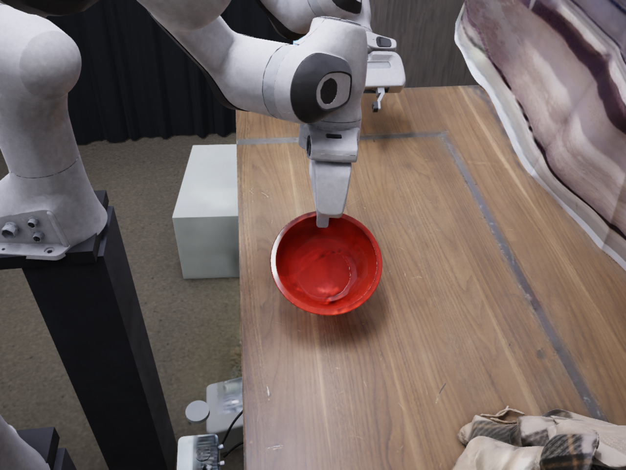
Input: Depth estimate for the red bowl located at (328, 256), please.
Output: Roughly 0.95 m from the viewpoint.
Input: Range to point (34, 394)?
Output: 1.83 m or so.
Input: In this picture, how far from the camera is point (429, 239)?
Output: I'd estimate 1.08 m.
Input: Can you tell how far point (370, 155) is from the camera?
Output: 1.28 m from the camera.
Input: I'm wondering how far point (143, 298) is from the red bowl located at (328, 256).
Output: Looks like 1.35 m.
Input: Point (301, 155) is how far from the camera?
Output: 1.28 m.
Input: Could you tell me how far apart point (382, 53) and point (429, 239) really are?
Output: It's about 0.41 m.
